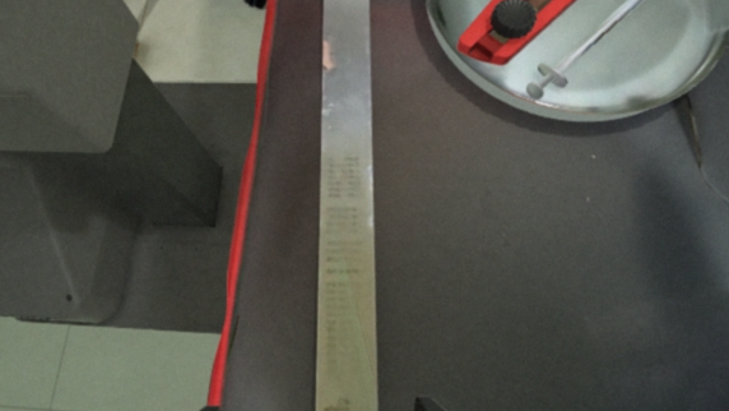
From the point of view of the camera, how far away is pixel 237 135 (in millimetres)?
850

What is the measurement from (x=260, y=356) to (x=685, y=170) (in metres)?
0.219

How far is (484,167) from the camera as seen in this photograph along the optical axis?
22.3 cm

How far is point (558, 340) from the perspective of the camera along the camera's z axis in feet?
0.654

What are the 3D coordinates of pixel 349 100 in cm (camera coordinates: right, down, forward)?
(-0.9, -5.6, 23.1)

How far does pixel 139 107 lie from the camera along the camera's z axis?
508 mm

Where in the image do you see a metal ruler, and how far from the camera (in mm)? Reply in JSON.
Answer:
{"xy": [357, 347], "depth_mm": 192}

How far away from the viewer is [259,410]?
18.8 cm

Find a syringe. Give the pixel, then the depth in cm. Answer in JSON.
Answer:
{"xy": [557, 69], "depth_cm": 22.8}

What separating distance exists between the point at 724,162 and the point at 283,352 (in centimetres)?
22.7

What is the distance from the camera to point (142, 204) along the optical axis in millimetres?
671

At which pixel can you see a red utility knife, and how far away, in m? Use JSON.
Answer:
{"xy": [516, 22], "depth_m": 0.225}

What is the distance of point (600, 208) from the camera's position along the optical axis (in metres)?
0.217

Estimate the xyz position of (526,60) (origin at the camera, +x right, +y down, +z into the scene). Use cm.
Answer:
(8.5, -7.7, 23.9)

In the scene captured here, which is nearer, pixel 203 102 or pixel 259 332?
pixel 259 332

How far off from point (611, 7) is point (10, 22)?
15.46 inches

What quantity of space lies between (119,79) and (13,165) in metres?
0.278

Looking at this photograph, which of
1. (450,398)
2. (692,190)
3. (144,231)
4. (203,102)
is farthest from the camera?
(203,102)

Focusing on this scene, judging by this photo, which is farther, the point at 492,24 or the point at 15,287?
the point at 15,287

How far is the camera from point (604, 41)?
24.3 cm
